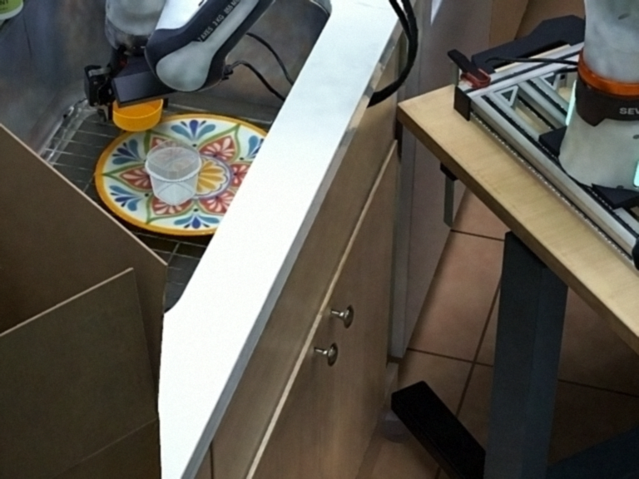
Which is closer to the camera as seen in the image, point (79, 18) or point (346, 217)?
point (346, 217)

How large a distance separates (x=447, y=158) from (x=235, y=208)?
20.36 inches

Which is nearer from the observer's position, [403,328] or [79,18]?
[79,18]

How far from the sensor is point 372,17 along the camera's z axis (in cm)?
232.8

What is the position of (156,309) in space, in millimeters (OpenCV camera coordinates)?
(-136, 58, 1468)

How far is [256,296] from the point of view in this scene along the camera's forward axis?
190.2cm

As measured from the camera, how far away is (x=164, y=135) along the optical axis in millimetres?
2464

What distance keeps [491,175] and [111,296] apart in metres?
1.057

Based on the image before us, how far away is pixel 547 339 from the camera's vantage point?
96.46 inches

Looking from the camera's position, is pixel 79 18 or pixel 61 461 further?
pixel 79 18

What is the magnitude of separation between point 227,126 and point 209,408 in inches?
30.59

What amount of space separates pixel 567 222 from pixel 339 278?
309 millimetres

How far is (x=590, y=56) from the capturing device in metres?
2.229

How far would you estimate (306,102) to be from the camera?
217.8 cm

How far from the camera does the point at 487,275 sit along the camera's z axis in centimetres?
331.2

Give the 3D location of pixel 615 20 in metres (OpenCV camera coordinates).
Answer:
(0.366, -0.271, 2.187)

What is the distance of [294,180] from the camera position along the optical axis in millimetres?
2059
